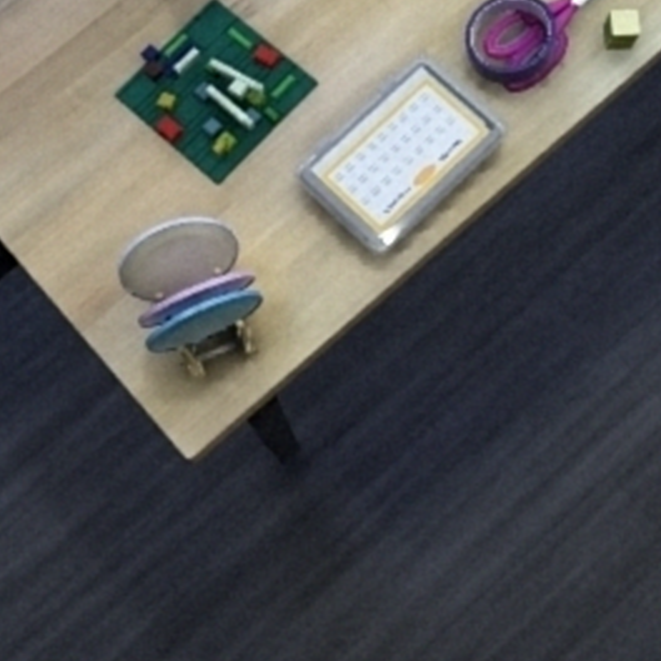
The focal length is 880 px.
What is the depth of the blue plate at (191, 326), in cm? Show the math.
True size ≈ 11.7 cm
Edges: (145, 344), (262, 297)
Size in the image = √((262 - 145)² + (344 - 297)²) = 126 px
Depth = focal length · true size / size in the image = 880 · 11.7 / 126 = 81.7 cm
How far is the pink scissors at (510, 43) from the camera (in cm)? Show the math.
True size ≈ 6.7 cm
Edges: (493, 58), (540, 17)
Size in the image = √((540 - 493)² + (58 - 17)²) = 62 px
Depth = focal length · true size / size in the image = 880 · 6.7 / 62 = 95.1 cm
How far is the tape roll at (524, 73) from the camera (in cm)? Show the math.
True size ≈ 9.3 cm
Edges: (465, 38), (555, 38)
Size in the image = 555 - 465 = 90 px
Depth = focal length · true size / size in the image = 880 · 9.3 / 90 = 90.9 cm
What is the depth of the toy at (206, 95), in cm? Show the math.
True size ≈ 16.1 cm
Edges: (166, 142), (260, 34)
Size in the image = √((260 - 166)² + (142 - 34)²) = 143 px
Depth = focal length · true size / size in the image = 880 · 16.1 / 143 = 99.1 cm
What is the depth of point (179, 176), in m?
0.938
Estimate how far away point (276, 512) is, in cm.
174.8
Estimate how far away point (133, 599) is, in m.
1.722
